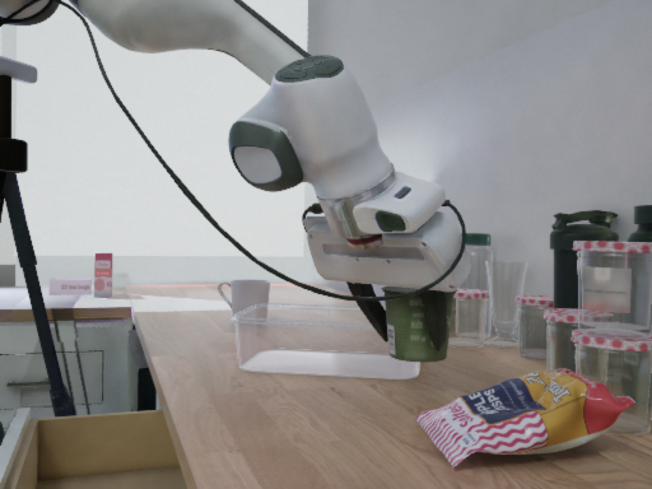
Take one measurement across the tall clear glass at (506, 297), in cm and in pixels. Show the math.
Physical size ≈ 14.9 cm
Edges: (506, 261), (506, 347)
Size in the image = 347 − 261 = 86 px
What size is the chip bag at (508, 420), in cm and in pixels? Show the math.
Physical size ≈ 16.3 cm
Edges: (431, 440), (613, 394)
Size in the image = √((613 − 431)² + (440 − 394)²) = 188 px
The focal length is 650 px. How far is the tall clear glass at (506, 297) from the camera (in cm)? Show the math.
Distance = focal length × physical size ÷ size in the image = 650 × 14.9 ÷ 86 = 112.6 cm
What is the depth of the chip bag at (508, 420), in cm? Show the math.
Distance = focal length × physical size ÷ size in the image = 650 × 16.3 ÷ 188 = 56.4 cm
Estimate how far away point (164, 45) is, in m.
0.743
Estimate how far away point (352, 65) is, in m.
2.024
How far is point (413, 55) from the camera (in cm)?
161.1
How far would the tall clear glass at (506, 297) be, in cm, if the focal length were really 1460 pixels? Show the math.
Distance = focal length × physical size ÷ size in the image = 1460 × 14.9 ÷ 86 = 253.0 cm
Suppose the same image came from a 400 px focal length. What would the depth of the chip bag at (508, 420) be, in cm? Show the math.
Distance = focal length × physical size ÷ size in the image = 400 × 16.3 ÷ 188 = 34.7 cm
